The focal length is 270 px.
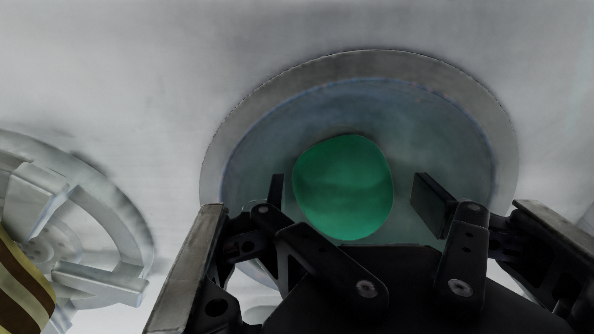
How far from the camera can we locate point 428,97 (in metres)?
0.128

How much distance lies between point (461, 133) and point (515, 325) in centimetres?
9.4

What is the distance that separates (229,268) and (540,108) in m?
0.151

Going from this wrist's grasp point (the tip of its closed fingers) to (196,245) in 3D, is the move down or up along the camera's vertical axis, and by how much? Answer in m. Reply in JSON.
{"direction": "down", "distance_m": 0.018}

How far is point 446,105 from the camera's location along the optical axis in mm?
123

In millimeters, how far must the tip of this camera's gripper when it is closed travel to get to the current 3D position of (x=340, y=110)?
45

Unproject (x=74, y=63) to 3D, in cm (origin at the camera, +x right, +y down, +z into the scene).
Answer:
(-8.9, -4.1, 10.7)

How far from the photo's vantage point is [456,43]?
0.332 ft

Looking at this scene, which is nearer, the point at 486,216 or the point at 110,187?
the point at 486,216

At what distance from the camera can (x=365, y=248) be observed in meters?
0.096

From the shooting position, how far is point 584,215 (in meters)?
0.146

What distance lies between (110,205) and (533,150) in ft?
0.679

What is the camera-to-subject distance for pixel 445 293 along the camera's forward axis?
71 millimetres

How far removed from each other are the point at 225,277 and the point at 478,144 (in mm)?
132

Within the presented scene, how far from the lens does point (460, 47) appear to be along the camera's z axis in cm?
10.2

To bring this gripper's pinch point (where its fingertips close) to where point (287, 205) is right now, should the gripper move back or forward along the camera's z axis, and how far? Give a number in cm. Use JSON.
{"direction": "forward", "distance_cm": 3.1}

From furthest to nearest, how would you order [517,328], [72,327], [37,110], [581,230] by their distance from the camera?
[72,327], [37,110], [581,230], [517,328]

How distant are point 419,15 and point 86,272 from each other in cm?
19.9

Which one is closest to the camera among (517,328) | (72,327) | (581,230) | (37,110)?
(517,328)

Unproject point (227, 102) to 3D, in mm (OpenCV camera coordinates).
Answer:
(-30, -28, 115)

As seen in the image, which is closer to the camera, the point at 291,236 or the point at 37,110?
the point at 291,236

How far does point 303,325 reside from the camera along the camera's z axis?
7.0 centimetres

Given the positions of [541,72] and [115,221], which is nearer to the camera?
[541,72]

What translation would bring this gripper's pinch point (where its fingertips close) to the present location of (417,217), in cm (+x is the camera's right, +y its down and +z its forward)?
(5.4, 2.7, 1.5)

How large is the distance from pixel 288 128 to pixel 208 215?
86 mm

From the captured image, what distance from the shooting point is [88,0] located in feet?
0.312

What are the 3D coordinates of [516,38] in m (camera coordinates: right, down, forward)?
(0.083, -0.049, 0.100)
